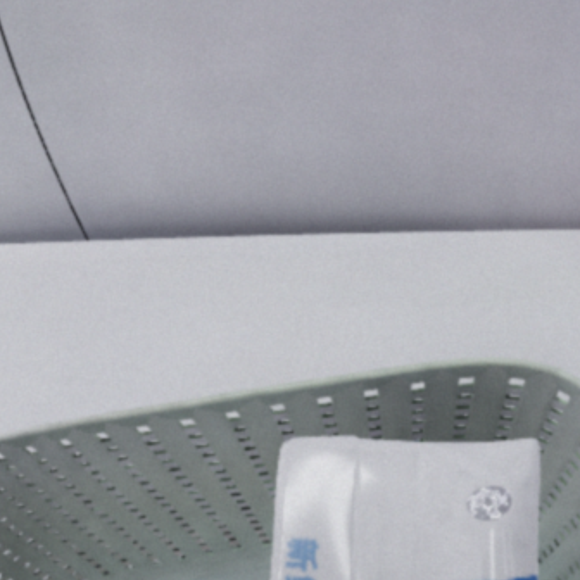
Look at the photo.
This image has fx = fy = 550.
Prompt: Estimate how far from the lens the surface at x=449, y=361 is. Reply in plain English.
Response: The surface at x=449, y=361 sits 11.8 centimeters from the camera.

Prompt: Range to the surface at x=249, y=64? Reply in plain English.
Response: The scene depth at the surface at x=249, y=64 is 23.4 centimeters.

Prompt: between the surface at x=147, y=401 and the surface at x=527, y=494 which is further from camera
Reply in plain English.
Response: Of the surface at x=147, y=401 and the surface at x=527, y=494, the one with the larger depth is the surface at x=147, y=401.

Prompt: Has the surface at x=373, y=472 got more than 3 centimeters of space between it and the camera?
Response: yes

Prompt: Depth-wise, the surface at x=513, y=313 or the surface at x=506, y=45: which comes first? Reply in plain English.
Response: For the surface at x=513, y=313 versus the surface at x=506, y=45, closer to the camera is the surface at x=506, y=45.

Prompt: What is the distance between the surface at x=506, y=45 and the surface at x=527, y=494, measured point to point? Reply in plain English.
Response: The distance separating the surface at x=506, y=45 and the surface at x=527, y=494 is roughly 20.0 centimeters.

